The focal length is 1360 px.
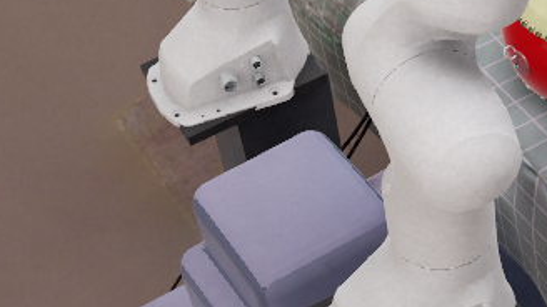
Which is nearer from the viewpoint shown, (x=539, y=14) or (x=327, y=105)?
(x=539, y=14)

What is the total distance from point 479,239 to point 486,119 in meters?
0.215

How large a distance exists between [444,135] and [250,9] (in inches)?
23.20

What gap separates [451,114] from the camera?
1196mm

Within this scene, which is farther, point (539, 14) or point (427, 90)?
point (539, 14)

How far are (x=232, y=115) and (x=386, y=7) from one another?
1.882ft

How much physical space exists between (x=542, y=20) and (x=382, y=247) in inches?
14.87

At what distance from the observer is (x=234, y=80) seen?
5.763 ft

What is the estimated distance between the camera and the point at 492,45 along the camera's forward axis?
5.949 feet

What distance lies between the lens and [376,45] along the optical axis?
1.268 meters

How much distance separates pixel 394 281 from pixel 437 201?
235 millimetres

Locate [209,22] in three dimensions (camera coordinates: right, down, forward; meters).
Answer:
(-0.083, -0.169, 1.754)

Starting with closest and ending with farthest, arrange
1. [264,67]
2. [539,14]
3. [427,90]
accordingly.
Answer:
1. [427,90]
2. [539,14]
3. [264,67]

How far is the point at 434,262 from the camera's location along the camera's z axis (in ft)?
4.535

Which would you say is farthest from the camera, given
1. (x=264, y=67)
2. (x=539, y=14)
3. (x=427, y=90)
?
(x=264, y=67)

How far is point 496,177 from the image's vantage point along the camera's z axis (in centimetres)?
119.7

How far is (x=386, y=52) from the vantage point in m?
1.260

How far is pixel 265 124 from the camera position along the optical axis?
6.042 feet

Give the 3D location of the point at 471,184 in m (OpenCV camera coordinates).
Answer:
(0.171, 0.027, 1.192)

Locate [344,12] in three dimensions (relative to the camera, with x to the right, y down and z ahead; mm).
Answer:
(102, -203, 1967)

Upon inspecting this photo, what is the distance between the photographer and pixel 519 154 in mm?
1211

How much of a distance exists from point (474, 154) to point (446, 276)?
0.810 ft
